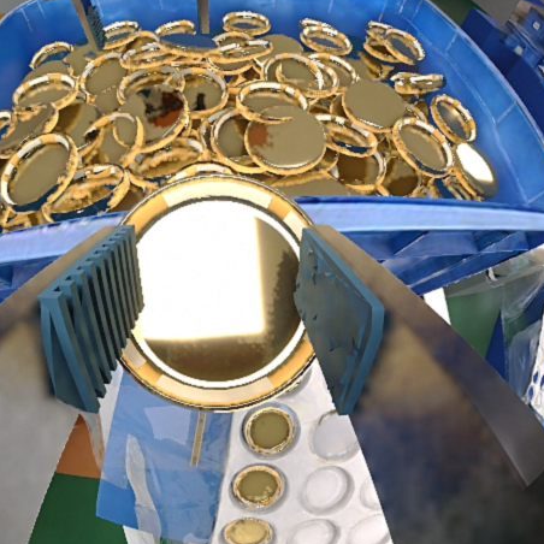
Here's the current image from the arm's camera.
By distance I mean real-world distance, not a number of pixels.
Please determine how far apart pixel [78, 49] and pixel [42, 185] are. No need to be exact. Write numbers in words.
Twenty-six centimetres
Say the depth of pixel [42, 185]. No need to be exact. Write numbers in words.
Fifteen centimetres
Compute the norm of the vector from pixel [364, 301] to pixel [182, 366]. No need to be exact. Write numbers in words.
Six centimetres
